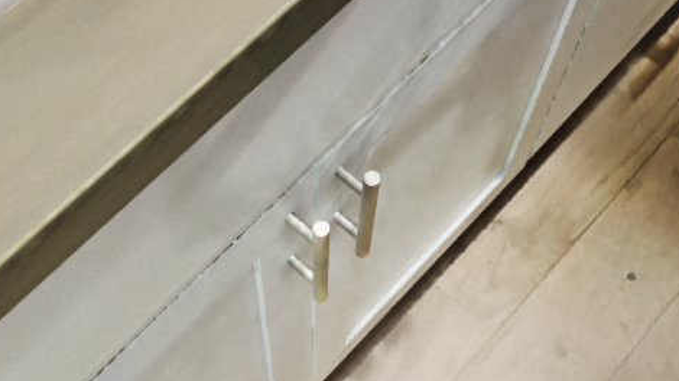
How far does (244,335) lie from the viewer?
82.8cm

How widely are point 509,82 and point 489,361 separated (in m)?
0.502

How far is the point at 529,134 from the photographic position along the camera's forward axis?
1.217 metres

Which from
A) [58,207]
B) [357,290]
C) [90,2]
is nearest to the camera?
[58,207]

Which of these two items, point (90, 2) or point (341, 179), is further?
point (341, 179)

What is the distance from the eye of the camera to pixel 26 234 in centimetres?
41.1

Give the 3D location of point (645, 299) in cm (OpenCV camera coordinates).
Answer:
(42.4, 15.2, 140.4)

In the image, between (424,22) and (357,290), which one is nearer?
(424,22)

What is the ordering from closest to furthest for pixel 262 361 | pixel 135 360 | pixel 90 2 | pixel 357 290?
pixel 90 2 → pixel 135 360 → pixel 262 361 → pixel 357 290

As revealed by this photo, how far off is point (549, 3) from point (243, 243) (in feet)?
1.337

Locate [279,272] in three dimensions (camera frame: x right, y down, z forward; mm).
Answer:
(-46, 62, 766)

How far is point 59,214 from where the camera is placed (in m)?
0.418

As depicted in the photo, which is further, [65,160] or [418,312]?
[418,312]

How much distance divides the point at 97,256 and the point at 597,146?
1.136 m

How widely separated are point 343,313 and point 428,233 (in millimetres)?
169

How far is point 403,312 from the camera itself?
4.541 ft

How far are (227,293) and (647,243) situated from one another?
888mm

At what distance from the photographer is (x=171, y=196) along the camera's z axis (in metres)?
0.520

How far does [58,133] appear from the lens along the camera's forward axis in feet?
1.419

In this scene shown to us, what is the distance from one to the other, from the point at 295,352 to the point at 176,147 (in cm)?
55.2

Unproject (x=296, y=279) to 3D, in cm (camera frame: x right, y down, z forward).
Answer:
(-3.5, 7.3, 81.8)

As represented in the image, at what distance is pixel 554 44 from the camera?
102.1 cm

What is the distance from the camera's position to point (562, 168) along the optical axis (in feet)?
4.893
